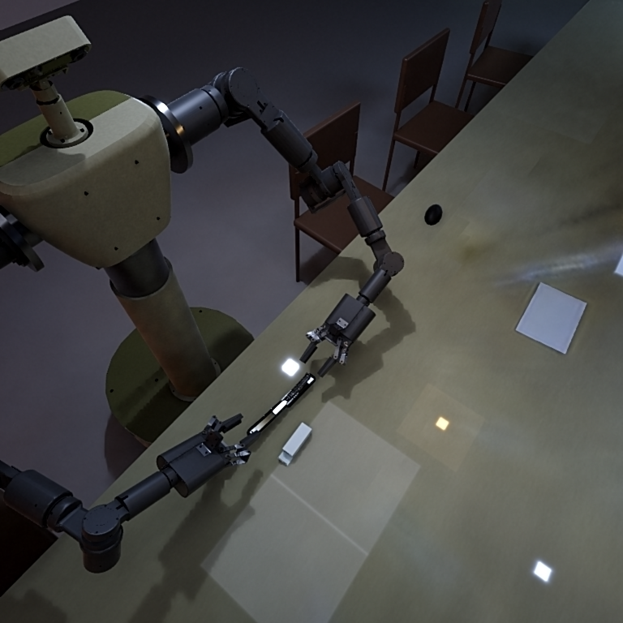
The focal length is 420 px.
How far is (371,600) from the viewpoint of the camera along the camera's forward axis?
849 millimetres

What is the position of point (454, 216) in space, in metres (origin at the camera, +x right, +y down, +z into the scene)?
(0.500, -0.330, 1.473)

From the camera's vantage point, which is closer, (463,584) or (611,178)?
(463,584)

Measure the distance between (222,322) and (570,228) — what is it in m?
1.32

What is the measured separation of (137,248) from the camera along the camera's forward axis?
89.2 cm

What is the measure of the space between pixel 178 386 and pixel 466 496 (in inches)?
37.88

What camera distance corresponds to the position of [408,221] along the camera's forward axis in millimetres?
1462

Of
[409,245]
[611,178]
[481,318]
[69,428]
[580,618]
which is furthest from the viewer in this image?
[69,428]

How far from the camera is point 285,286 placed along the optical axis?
7.379 feet

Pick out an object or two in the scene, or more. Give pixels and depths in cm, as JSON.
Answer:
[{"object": "chair", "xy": [418, 131], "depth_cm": 225.6}, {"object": "black stapler", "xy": [301, 388], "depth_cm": 109.7}, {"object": "white paper sheet", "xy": [558, 307], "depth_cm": 125.1}, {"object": "white box", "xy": [299, 434], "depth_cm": 101.9}]

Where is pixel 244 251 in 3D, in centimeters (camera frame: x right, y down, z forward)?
(-37.9, -33.8, 239.1)

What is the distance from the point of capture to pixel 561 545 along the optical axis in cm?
90.3

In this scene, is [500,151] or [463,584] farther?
[500,151]

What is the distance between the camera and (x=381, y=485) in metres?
0.97

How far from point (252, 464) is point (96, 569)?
37.4 centimetres

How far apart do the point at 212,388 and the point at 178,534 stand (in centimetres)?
34.3

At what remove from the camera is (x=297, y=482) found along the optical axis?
97.7 cm

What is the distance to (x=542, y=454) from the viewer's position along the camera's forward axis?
1011 mm
